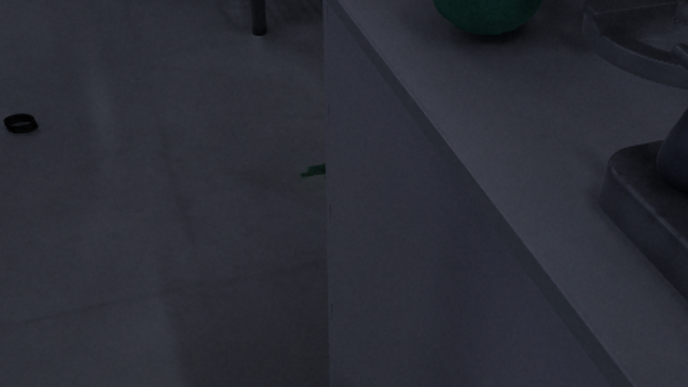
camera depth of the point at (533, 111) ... 440 mm
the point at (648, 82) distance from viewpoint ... 462 mm
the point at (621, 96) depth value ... 451 mm
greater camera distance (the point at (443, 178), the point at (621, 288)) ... the point at (443, 178)
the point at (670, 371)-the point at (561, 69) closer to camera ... the point at (670, 371)
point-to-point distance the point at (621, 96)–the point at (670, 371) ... 187 mm
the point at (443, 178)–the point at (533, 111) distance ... 55 mm
